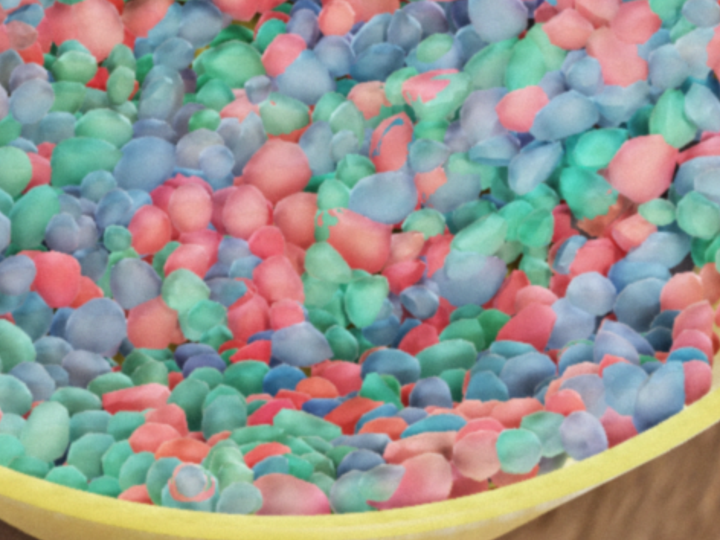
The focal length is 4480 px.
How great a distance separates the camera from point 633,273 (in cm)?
59.6

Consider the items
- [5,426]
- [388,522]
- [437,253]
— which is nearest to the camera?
[388,522]

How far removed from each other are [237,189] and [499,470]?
0.279ft

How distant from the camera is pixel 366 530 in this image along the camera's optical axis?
1.702ft

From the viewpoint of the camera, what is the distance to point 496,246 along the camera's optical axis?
0.60m

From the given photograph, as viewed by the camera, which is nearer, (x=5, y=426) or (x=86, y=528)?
(x=86, y=528)

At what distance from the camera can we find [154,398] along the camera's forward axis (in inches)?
22.79

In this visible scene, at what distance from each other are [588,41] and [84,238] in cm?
7.3

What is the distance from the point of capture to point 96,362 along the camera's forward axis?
589 mm

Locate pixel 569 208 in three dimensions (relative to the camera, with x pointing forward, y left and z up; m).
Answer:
(0.611, -0.029, 0.008)

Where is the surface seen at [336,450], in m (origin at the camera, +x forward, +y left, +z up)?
(0.542, 0.003, -0.022)

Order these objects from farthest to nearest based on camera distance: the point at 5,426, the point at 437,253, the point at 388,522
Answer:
the point at 437,253, the point at 5,426, the point at 388,522

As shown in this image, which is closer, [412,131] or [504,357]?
[504,357]

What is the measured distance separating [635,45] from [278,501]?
10.8 cm

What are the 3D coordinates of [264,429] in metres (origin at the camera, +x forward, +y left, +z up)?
(0.550, 0.012, -0.020)

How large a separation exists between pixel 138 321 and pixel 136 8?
0.174 feet

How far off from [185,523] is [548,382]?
6.5 cm

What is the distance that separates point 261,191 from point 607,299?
0.170 feet

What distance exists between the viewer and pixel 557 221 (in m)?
0.61

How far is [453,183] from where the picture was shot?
0.61 metres

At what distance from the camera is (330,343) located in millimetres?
597

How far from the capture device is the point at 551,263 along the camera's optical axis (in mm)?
609
